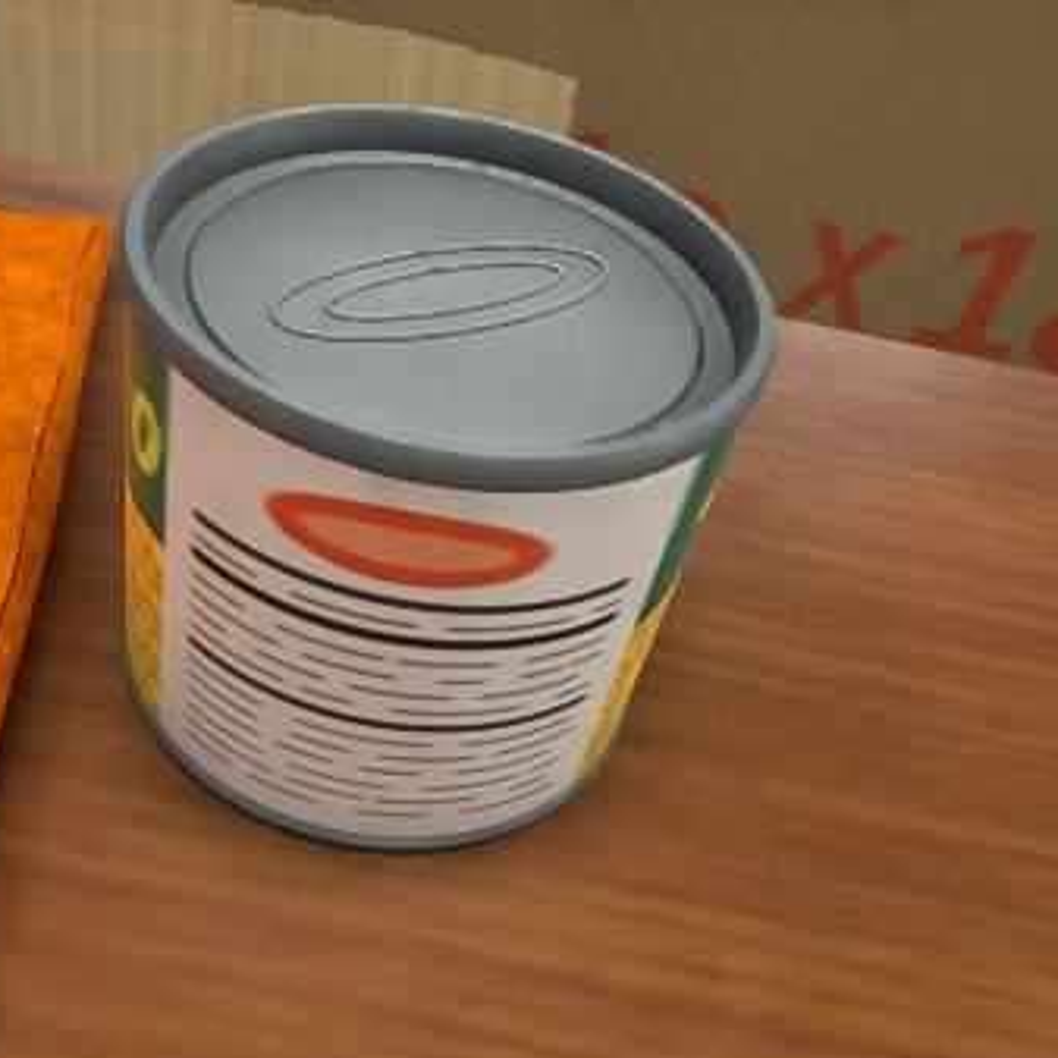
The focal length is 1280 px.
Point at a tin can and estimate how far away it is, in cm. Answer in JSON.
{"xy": [541, 682], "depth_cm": 12.5}
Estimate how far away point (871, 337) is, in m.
0.238
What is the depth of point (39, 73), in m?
0.240
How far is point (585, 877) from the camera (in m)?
0.143
